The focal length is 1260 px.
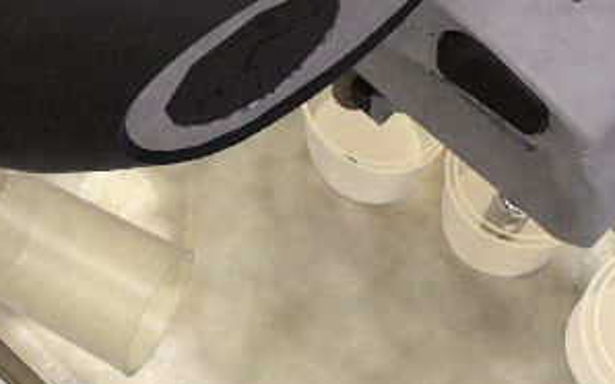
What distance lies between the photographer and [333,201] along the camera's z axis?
54.9cm

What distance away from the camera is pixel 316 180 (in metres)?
0.551

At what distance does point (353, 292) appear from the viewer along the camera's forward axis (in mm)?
536

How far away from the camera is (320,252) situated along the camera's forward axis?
54.1 cm

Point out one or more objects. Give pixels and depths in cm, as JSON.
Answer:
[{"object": "plastic cup", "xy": [126, 267], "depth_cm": 48.2}]

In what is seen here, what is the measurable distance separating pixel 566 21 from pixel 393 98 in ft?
0.331

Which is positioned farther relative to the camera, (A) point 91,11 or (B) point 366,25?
(B) point 366,25

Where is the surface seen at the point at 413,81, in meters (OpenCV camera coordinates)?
(0.030, -0.031, 0.355)

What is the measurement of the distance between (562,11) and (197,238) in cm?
28.9

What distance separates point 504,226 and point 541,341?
5.5 centimetres

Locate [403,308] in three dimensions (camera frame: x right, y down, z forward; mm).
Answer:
(41, 49, 535)

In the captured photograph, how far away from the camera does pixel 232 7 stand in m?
0.170

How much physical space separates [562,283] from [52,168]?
0.375 m

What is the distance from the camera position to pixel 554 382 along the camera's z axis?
0.527 m

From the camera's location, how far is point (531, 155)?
0.336 meters

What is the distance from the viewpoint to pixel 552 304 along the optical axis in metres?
0.538
